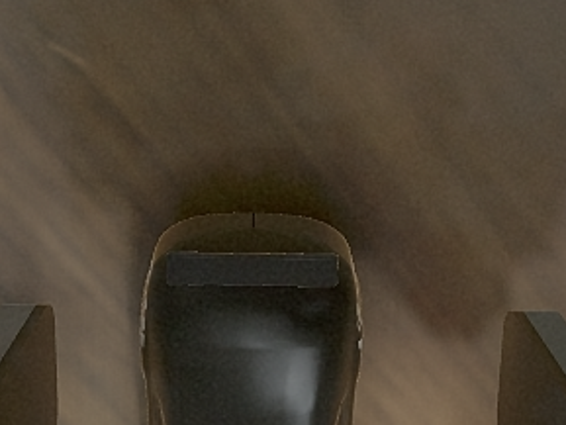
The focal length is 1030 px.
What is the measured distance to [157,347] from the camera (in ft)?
0.50

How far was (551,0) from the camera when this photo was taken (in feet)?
0.49

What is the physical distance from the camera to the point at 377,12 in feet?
0.49

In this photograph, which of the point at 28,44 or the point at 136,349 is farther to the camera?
the point at 136,349

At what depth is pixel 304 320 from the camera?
0.489 feet

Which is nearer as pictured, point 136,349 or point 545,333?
point 545,333

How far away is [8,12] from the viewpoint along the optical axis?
0.15 m

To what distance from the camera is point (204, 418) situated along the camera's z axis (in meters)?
0.15

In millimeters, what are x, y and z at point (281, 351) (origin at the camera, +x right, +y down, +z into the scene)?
(0, 20, 149)

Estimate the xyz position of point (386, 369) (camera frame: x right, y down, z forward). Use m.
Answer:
(0.017, 0.026, 0.175)

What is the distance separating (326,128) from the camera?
0.517 feet

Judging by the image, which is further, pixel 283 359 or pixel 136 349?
pixel 136 349

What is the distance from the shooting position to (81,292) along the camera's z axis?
168 millimetres

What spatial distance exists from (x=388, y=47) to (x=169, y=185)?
4.0cm

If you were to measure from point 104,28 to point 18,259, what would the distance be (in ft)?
0.13

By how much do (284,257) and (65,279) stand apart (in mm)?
42

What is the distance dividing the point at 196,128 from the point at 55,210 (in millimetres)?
26
